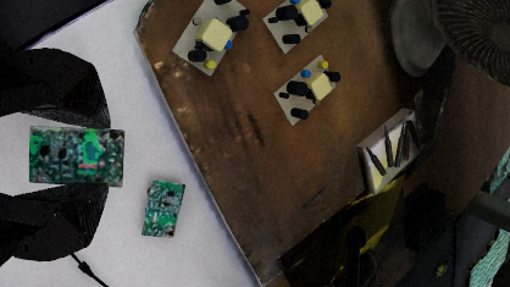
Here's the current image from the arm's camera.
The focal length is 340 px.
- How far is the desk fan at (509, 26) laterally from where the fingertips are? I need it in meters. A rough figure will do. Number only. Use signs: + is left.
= -0.31
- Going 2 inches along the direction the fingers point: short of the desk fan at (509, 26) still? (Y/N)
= N
